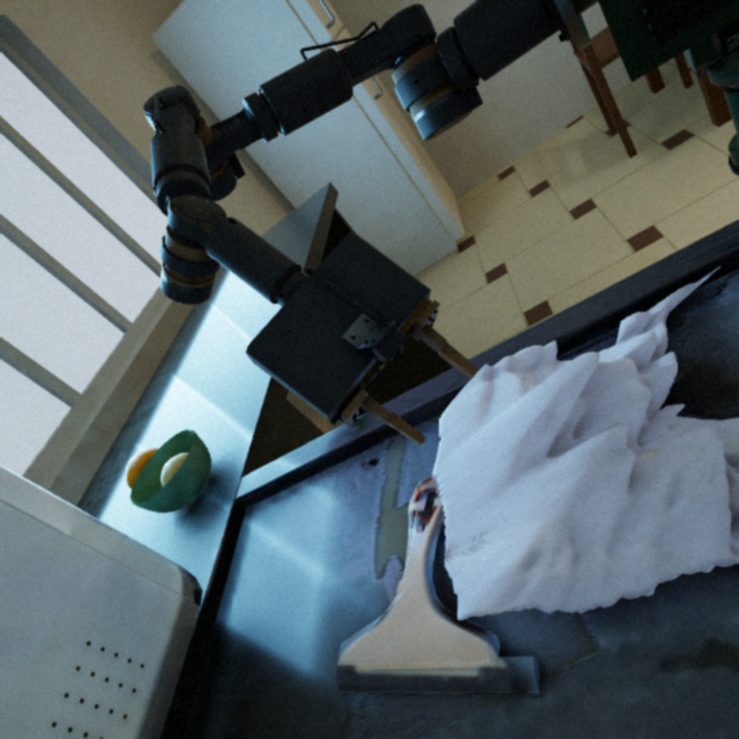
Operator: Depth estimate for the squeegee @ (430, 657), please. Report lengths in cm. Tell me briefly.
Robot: Around 38.3 cm.
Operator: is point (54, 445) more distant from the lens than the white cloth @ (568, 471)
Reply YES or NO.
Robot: YES
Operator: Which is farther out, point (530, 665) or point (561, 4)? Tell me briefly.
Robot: Point (561, 4) lies farther out.
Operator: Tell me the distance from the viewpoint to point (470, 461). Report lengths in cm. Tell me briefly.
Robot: Its depth is about 43.9 cm.
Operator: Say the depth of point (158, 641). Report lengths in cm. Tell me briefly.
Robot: It's 50.4 cm away.
